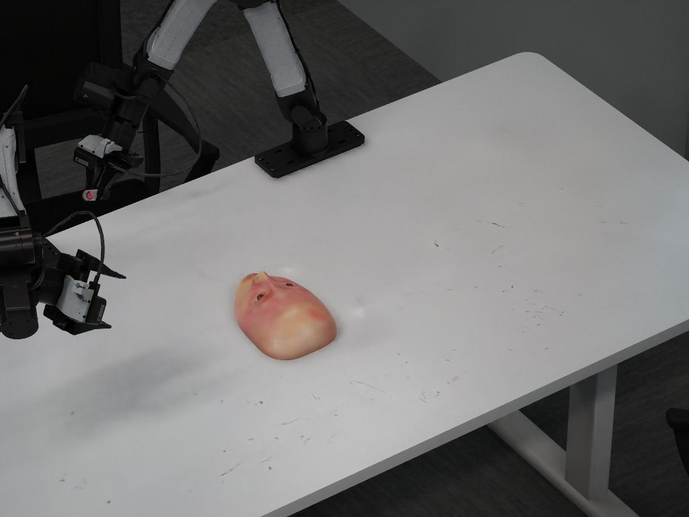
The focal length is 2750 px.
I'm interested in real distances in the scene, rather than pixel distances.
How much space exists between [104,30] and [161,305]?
31.91 inches

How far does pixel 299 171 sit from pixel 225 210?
0.569 ft

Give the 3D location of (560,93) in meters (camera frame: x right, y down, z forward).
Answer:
(0.399, -0.303, 5.064)

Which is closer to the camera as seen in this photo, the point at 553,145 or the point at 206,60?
the point at 553,145

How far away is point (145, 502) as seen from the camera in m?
4.179

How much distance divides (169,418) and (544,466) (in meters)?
1.250

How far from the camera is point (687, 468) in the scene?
14.878ft

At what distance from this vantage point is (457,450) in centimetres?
546.7

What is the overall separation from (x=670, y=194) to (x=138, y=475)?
1152 mm

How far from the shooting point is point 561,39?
237.19 inches

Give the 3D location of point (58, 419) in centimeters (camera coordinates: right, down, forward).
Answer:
(-45.0, 25.4, 433.3)

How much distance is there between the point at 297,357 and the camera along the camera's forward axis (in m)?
4.451

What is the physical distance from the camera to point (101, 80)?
4762mm

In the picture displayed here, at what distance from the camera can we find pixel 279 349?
444.2 centimetres

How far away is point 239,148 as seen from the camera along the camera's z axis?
630.3cm

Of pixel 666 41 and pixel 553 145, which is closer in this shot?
pixel 553 145

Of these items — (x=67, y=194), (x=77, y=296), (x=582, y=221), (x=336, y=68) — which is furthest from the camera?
(x=336, y=68)

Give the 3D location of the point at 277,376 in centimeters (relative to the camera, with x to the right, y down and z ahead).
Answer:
(-10.8, 19.0, 441.7)

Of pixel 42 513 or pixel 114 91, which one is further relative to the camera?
pixel 114 91

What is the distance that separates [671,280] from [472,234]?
354 millimetres

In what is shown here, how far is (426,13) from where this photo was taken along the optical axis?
6472 mm

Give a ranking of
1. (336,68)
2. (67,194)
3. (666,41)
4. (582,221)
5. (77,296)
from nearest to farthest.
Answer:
(77,296) → (582,221) → (67,194) → (666,41) → (336,68)

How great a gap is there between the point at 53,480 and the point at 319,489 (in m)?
0.410
